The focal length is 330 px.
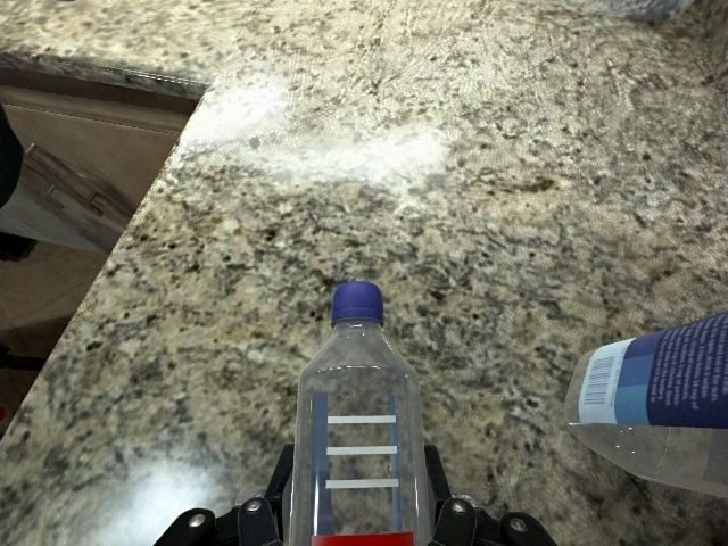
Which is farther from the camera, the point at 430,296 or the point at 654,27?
the point at 654,27

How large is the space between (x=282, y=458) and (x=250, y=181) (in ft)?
0.67

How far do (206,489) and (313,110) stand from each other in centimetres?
29.5

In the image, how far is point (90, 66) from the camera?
324 millimetres

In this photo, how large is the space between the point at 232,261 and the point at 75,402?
12.6 cm

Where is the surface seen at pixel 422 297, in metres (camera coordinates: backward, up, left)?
(-0.229, -0.017, -0.041)

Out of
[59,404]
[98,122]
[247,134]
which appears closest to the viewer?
[59,404]

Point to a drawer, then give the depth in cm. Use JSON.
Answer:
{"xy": [8, 222], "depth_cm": 96.9}

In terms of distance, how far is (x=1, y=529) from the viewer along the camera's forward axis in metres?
0.18

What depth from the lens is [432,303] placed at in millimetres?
227

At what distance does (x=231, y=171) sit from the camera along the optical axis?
0.892ft

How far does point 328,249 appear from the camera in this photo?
0.24 m

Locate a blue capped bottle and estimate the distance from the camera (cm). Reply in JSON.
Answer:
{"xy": [367, 429], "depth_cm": 14.3}

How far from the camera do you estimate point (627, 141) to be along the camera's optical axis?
0.930 ft

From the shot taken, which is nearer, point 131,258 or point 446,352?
point 446,352

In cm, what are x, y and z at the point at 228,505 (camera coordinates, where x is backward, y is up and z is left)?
(-18.2, -12.9, 7.5)

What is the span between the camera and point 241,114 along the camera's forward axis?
0.30m

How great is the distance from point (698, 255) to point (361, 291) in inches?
10.04

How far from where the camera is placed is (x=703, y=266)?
23.8 cm
